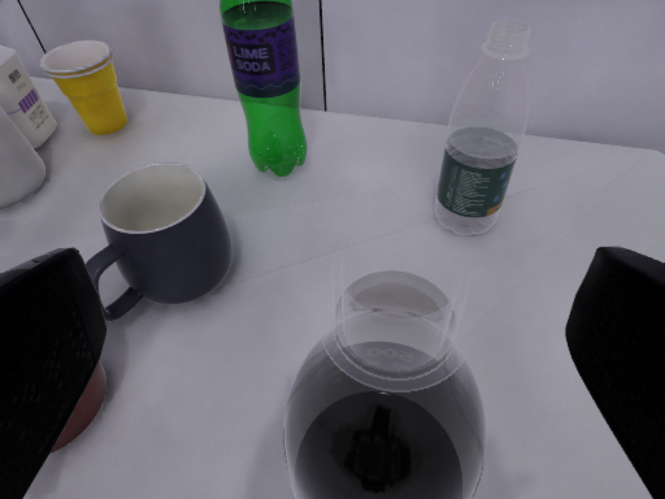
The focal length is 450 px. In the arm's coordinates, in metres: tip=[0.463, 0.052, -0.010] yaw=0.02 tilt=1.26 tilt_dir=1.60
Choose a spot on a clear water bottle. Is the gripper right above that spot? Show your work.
Clear water bottle: pixel (477, 137)
Going straight down, the gripper lands at: (339, 329)
Offset right in the picture ~ 0.102 m
Offset up in the picture ~ 0.233 m
Picture right, in the arm's axes = (cos(yaw), sin(yaw)) = (cos(0.02), sin(0.02)) = (1.000, 0.020)
Picture up, in the arm's axes = (-sin(yaw), cos(yaw)) = (-0.020, 1.000)
Move = offset right * picture right + offset up * picture up = 0.102 * (1.000, 0.020) + 0.233 * (-0.020, 1.000) = (0.097, 0.235) m
Target = tip + move = (0.463, 0.052) + (0.097, 0.235) = (0.560, 0.287) m
Distance to move = sqrt(0.097**2 + 0.235**2) = 0.254 m
Lined up (within 0.02 m)? 0.254 >= 0.02, so no
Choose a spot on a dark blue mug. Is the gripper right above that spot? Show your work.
Dark blue mug: pixel (156, 252)
Going straight down, the gripper lands at: (339, 329)
Offset right in the picture ~ -0.132 m
Offset up in the picture ~ 0.162 m
Picture right, in the arm's axes = (cos(yaw), sin(yaw)) = (cos(0.02), sin(0.02)) = (1.000, 0.020)
Picture up, in the arm's axes = (-sin(yaw), cos(yaw)) = (-0.020, 1.000)
Move = offset right * picture right + offset up * picture up = -0.132 * (1.000, 0.020) + 0.162 * (-0.020, 1.000) = (-0.135, 0.159) m
Target = tip + move = (0.463, 0.052) + (-0.135, 0.159) = (0.328, 0.211) m
Distance to move = sqrt((-0.135)**2 + 0.159**2) = 0.209 m
Lined up (within 0.02 m)? 0.209 >= 0.02, so no
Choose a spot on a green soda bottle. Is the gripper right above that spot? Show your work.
Green soda bottle: pixel (281, 131)
Going straight down, the gripper lands at: (339, 329)
Offset right in the picture ~ -0.057 m
Offset up in the picture ~ 0.323 m
Picture right, in the arm's axes = (cos(yaw), sin(yaw)) = (cos(0.02), sin(0.02)) = (1.000, 0.020)
Picture up, in the arm's axes = (-sin(yaw), cos(yaw)) = (-0.020, 1.000)
Move = offset right * picture right + offset up * picture up = -0.057 * (1.000, 0.020) + 0.323 * (-0.020, 1.000) = (-0.063, 0.322) m
Target = tip + move = (0.463, 0.052) + (-0.063, 0.322) = (0.400, 0.374) m
Distance to move = sqrt((-0.063)**2 + 0.322**2) = 0.328 m
Lined up (within 0.02 m)? 0.328 >= 0.02, so no
